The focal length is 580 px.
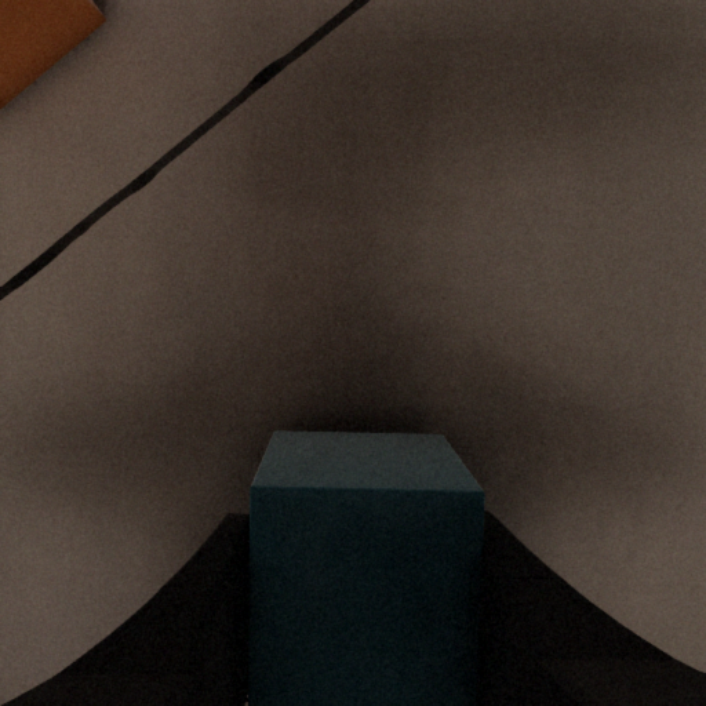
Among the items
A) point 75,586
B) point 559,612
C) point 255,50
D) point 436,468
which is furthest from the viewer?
point 75,586

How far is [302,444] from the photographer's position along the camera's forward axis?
12.5 centimetres

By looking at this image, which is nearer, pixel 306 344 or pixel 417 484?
pixel 417 484

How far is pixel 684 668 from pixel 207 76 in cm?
13.9

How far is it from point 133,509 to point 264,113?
0.10 m

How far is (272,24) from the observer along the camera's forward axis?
0.13m

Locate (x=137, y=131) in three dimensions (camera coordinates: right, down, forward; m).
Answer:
(-0.050, -0.051, 0.134)

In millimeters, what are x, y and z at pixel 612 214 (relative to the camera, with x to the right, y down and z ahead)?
(62, -33, 139)

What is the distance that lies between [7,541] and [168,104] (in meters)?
0.12

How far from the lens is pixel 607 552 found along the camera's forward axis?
152mm

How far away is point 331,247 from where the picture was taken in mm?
139

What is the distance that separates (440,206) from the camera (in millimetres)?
138

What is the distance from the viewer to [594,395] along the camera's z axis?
145 mm

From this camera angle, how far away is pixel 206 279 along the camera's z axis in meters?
0.14

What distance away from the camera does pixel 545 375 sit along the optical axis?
0.474 ft

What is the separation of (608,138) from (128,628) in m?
0.14

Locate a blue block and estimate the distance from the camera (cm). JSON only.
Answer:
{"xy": [407, 590], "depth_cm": 10.0}

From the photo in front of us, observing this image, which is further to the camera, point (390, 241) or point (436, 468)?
point (390, 241)
